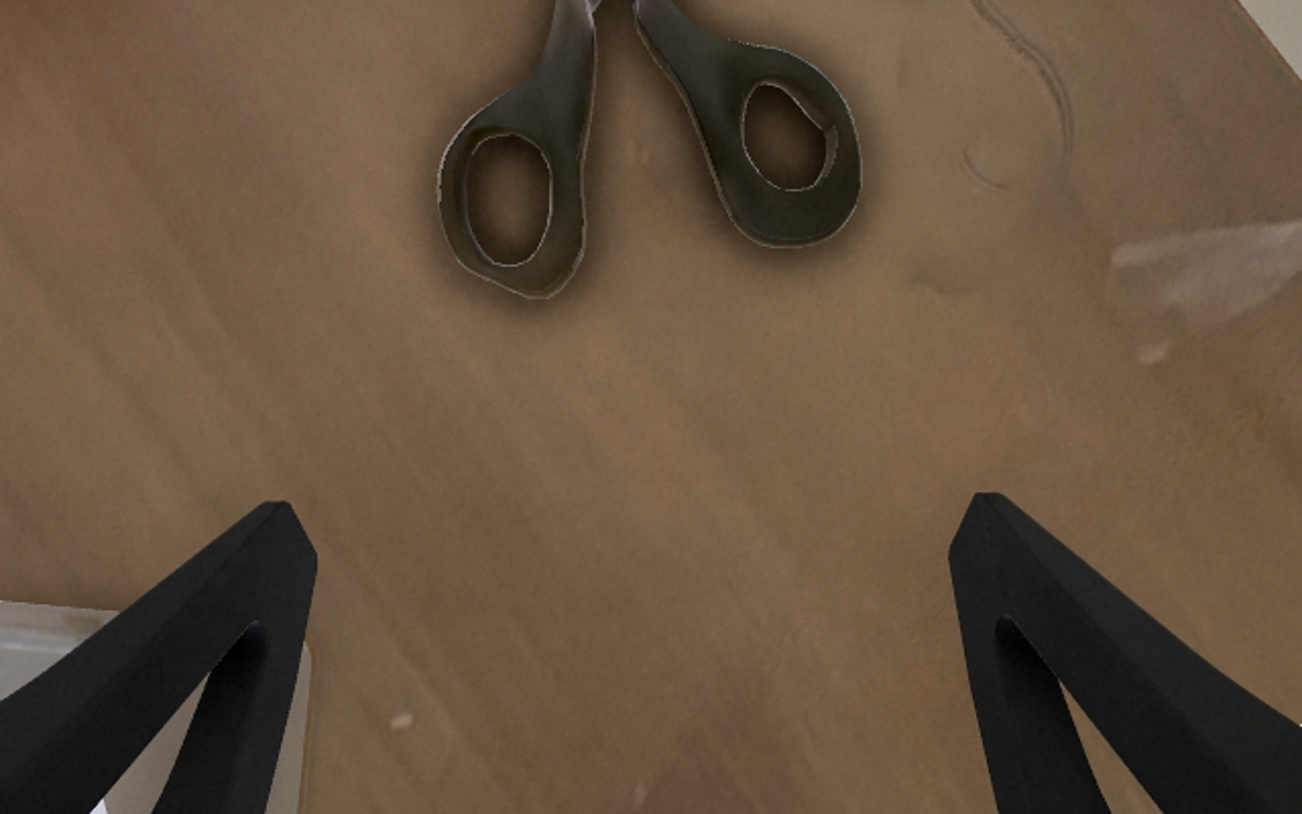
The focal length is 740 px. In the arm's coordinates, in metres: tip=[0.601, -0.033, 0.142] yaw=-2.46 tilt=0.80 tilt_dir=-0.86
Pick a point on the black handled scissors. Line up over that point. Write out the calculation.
Black handled scissors: at (676, 47)
Spot straight below the gripper: (644, 488)
Error right in the picture ≈ 0.007 m
Error up in the picture ≈ 0.094 m
Picture right, in the arm's axes = (cos(yaw), sin(yaw)) = (cos(-2.46), sin(-2.46)) = (-0.777, -0.630)
Picture up, in the arm's axes = (-sin(yaw), cos(yaw)) = (0.630, -0.777)
Move = error right · picture right + error up · picture up = 0.007 · (-0.777, -0.630) + 0.094 · (0.630, -0.777) = (0.054, -0.077) m
New position = tip + move = (0.601, -0.033) + (0.054, -0.077) = (0.655, -0.110) m
Distance to move = √(0.054² + (-0.077)²) = 0.094 m
Lined up before the move (within 0.02 m)? 0.094 ≥ 0.02, so no
